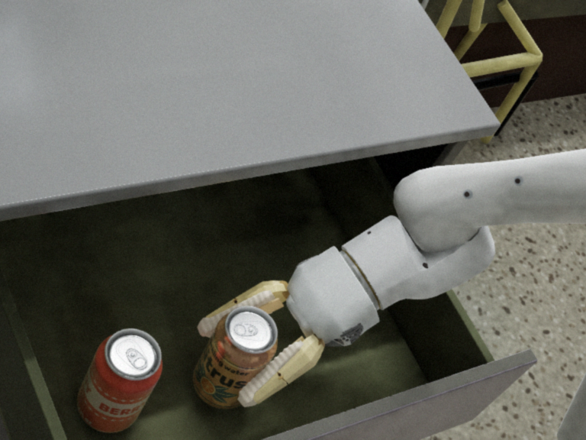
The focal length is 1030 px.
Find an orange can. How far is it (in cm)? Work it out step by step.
Position in the image: (252, 335)
Opposite edges: (207, 343), (261, 370)
Apparent span = sqrt((261 - 207)^2 + (370 - 343)^2) = 60 px
True span ≈ 6.2 cm
Depth = focal length * true span / apparent span = 1030 * 6.2 / 60 = 106.4 cm
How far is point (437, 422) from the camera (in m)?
1.181
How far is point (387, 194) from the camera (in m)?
1.241
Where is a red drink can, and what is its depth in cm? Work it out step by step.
Position in the image: (100, 398)
Opposite edges: (90, 365), (149, 395)
Apparent span = sqrt((149 - 90)^2 + (395 - 365)^2) = 66 px
True span ≈ 6.3 cm
Depth = focal length * true span / apparent span = 1030 * 6.3 / 66 = 98.3 cm
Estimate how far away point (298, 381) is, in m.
1.170
